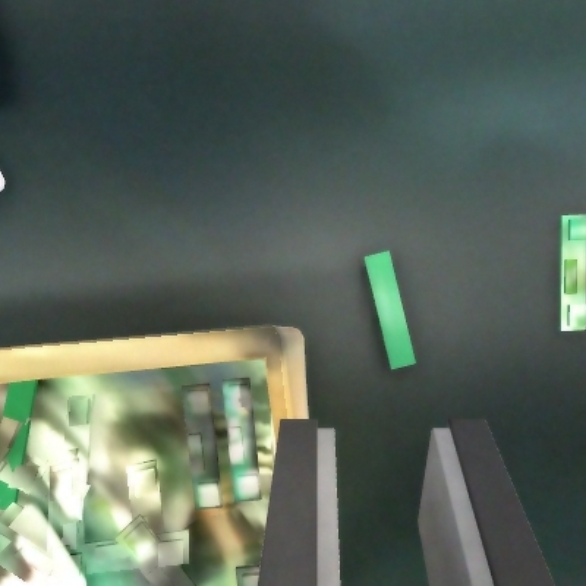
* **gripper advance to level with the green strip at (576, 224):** 10 cm
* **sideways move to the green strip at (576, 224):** right 8 cm
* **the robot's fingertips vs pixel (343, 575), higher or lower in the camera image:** higher
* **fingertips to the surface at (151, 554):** left 6 cm, down 6 cm, forward 2 cm
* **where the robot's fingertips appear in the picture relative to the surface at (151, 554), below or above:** above
